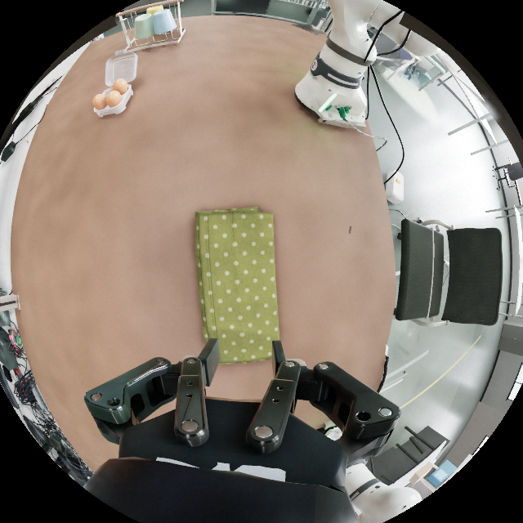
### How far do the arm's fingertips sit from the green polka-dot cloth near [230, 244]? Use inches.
approx. 9.9 inches

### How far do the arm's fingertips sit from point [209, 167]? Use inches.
approx. 14.7 inches

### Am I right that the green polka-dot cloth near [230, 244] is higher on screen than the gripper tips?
yes

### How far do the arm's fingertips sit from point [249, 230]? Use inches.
approx. 10.6 inches

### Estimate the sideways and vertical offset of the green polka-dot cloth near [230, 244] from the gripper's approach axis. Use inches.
1.7 inches to the left, then 3.9 inches up

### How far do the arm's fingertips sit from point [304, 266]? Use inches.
approx. 11.8 inches

